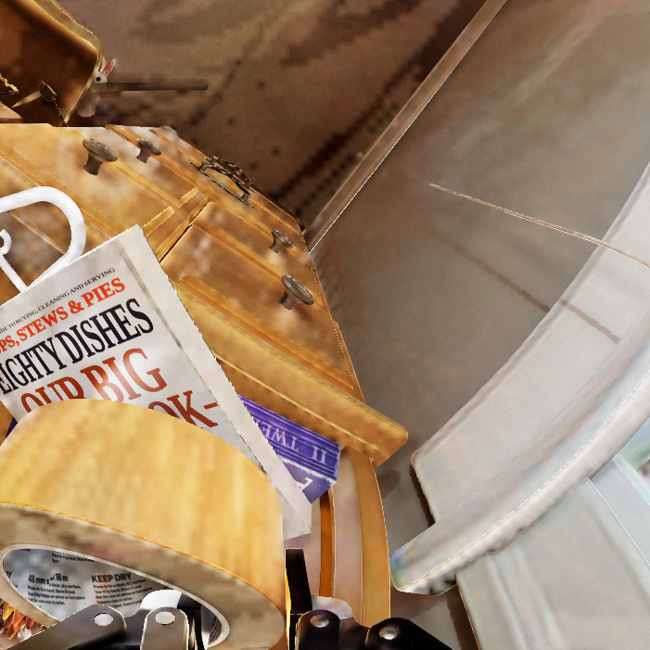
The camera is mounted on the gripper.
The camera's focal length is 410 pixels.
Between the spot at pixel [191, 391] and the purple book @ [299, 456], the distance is 8.1 cm.
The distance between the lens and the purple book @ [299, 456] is 20.8 cm.
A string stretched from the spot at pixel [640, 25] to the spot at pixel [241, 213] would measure 54.7 cm.
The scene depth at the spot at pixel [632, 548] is 12.2 cm.
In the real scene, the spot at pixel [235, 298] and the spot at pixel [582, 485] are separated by 22.8 cm, point to point.
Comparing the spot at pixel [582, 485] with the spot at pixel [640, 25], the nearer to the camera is the spot at pixel [582, 485].
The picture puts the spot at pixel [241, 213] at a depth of 52.0 cm.
